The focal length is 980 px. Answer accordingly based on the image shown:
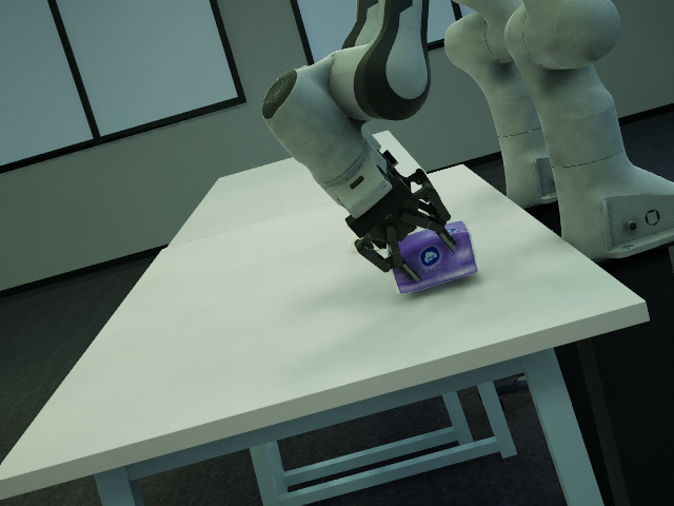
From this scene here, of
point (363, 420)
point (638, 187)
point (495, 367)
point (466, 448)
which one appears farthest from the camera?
point (363, 420)

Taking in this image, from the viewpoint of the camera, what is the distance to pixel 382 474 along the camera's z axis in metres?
2.594

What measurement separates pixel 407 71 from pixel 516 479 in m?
1.531

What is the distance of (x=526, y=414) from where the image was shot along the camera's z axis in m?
2.815

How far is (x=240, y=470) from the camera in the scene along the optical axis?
300.0 centimetres

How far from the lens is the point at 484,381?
1.211 meters

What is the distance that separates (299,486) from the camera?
277.2 centimetres

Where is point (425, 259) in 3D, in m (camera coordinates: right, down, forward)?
(0.128, 0.010, 1.413)

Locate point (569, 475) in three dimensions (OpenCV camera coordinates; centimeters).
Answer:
(29.3, 28.1, 123.6)

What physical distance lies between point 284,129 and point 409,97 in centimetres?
16.2

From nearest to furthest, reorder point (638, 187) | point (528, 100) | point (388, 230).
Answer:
point (388, 230) → point (638, 187) → point (528, 100)

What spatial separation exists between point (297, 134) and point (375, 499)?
155.3 cm

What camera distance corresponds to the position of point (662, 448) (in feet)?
4.957

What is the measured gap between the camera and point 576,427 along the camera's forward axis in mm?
1223

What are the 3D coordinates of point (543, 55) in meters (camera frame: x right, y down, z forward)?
(0.295, -0.281, 1.398)

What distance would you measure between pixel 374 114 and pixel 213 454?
18.49 inches

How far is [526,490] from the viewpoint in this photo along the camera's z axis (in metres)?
2.389

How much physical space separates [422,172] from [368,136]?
0.101 metres

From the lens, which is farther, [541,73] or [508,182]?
[508,182]

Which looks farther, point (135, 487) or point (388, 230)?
point (388, 230)

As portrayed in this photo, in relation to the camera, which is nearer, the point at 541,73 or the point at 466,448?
the point at 541,73

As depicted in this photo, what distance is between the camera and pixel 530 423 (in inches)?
108.36

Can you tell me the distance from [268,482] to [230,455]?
1.894 ft
